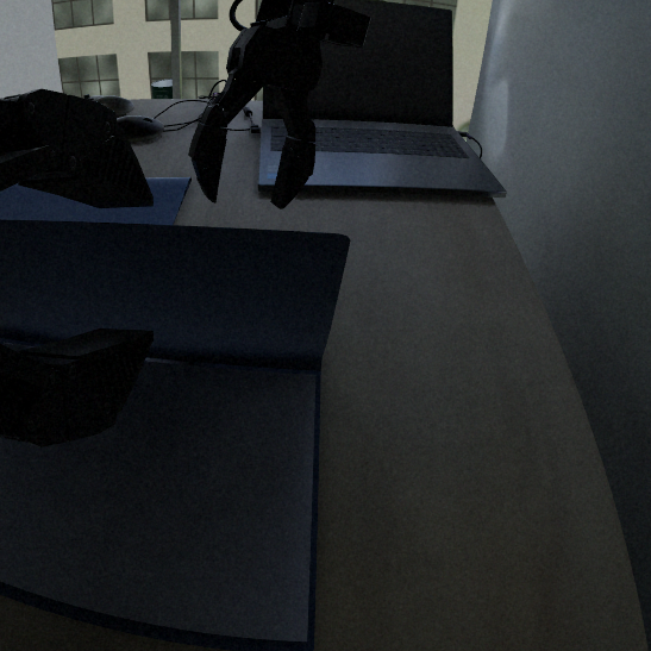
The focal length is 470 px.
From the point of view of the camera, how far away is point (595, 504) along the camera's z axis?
1.007 feet

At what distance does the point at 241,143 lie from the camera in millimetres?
722

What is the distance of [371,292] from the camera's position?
1.547ft

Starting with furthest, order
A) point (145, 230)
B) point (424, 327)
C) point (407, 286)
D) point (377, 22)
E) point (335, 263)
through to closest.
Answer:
1. point (377, 22)
2. point (407, 286)
3. point (424, 327)
4. point (335, 263)
5. point (145, 230)

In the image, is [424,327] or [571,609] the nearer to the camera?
[571,609]

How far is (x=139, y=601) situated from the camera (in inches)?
9.46

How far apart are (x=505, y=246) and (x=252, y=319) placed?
397mm

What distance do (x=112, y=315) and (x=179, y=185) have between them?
0.360 metres

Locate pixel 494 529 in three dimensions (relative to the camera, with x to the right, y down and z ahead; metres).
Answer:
(0.118, 0.146, 0.297)

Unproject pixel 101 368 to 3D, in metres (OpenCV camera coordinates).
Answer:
(-0.076, 0.016, 0.148)

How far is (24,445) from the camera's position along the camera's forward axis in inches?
11.94

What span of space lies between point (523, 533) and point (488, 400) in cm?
12.2

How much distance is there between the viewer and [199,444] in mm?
329

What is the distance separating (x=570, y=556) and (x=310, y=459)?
0.204 m

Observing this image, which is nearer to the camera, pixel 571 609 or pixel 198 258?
pixel 198 258

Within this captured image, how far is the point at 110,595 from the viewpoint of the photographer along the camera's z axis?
9.41 inches

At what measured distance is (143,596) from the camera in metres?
0.243

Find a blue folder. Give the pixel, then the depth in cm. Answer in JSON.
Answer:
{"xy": [221, 325], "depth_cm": 28.8}
